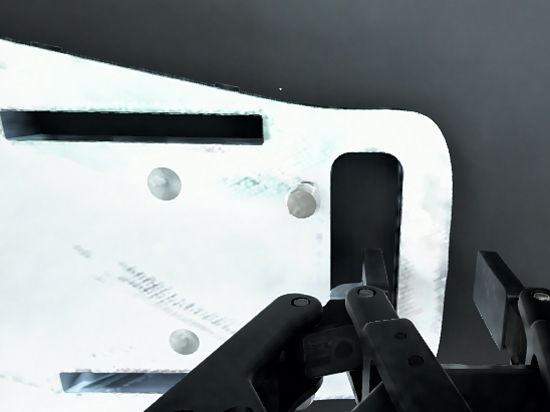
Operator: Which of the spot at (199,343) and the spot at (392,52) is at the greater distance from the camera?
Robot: the spot at (199,343)
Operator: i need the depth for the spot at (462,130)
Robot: roughly 17.0cm
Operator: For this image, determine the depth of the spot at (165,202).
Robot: roughly 17.8cm
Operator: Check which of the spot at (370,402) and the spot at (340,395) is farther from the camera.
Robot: the spot at (340,395)
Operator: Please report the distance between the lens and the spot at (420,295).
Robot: roughly 17.0cm
